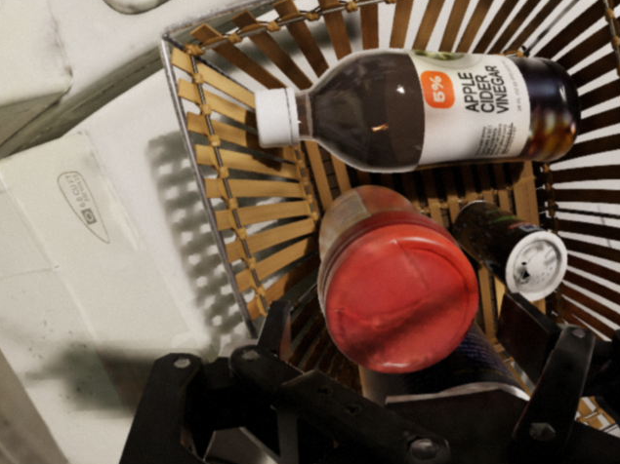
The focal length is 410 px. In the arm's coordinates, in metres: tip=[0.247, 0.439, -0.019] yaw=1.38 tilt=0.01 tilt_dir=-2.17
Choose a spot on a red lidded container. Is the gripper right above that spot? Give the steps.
Red lidded container: at (349, 220)
Spot straight below the gripper: (392, 298)
Offset right in the image ≈ -0.016 m
Offset up in the image ≈ 0.025 m
Image right, in the arm's axes = (cos(yaw), sin(yaw)) = (cos(1.38), sin(1.38)) = (0.190, 0.982)
Image up, in the arm's axes = (-sin(yaw), cos(yaw)) = (-0.982, 0.190)
Move = offset right × image right + offset up × image up = -0.016 × (0.190, 0.982) + 0.025 × (-0.982, 0.190) = (-0.028, -0.011) m
Goal = tip + move = (0.247, 0.439) + (-0.028, -0.011) = (0.219, 0.428) m
Length of the move = √((-0.028)² + (-0.011)²) = 0.030 m
Lined up (within 0.02 m)? 0.030 ≥ 0.02, so no
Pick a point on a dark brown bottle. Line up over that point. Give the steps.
Dark brown bottle: at (478, 118)
Spot straight below the gripper: (392, 298)
Offset right in the image ≈ 0.051 m
Offset up in the image ≈ 0.078 m
Image right, in the arm's axes = (cos(yaw), sin(yaw)) = (cos(1.38), sin(1.38)) = (0.190, 0.982)
Image up, in the arm's axes = (-sin(yaw), cos(yaw)) = (-0.982, 0.190)
Move = offset right × image right + offset up × image up = 0.051 × (0.190, 0.982) + 0.078 × (-0.982, 0.190) = (-0.067, 0.065) m
Goal = tip + move = (0.247, 0.439) + (-0.067, 0.065) = (0.180, 0.504) m
Length of the move = √((-0.067)² + 0.065²) = 0.093 m
Lined up to begin with (within 0.02 m)? 0.093 ≥ 0.02, so no
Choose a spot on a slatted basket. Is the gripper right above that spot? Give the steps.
Slatted basket: at (223, 186)
Spot straight below the gripper: (392, 298)
Offset right in the image ≈ -0.078 m
Offset up in the image ≈ 0.043 m
Image right, in the arm's axes = (cos(yaw), sin(yaw)) = (cos(1.38), sin(1.38)) = (0.190, 0.982)
Image up, in the arm's axes = (-sin(yaw), cos(yaw)) = (-0.982, 0.190)
Move = offset right × image right + offset up × image up = -0.078 × (0.190, 0.982) + 0.043 × (-0.982, 0.190) = (-0.057, -0.068) m
Goal = tip + move = (0.247, 0.439) + (-0.057, -0.068) = (0.190, 0.371) m
Length of the move = √((-0.057)² + (-0.068)²) = 0.089 m
Lined up (within 0.02 m)? 0.089 ≥ 0.02, so no
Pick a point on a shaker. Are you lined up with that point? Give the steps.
Shaker: at (533, 275)
Spot straight below the gripper: (392, 298)
Offset right in the image ≈ 0.085 m
Offset up in the image ≈ -0.004 m
Image right, in the arm's axes = (cos(yaw), sin(yaw)) = (cos(1.38), sin(1.38)) = (0.190, 0.982)
Image up, in the arm's axes = (-sin(yaw), cos(yaw)) = (-0.982, 0.190)
Move = offset right × image right + offset up × image up = 0.085 × (0.190, 0.982) + (-0.004) × (-0.982, 0.190) = (0.020, 0.083) m
Goal = tip + move = (0.247, 0.439) + (0.020, 0.083) = (0.267, 0.522) m
Length of the move = √(0.020² + 0.083²) = 0.085 m
Lined up (within 0.02 m)? 0.085 ≥ 0.02, so no
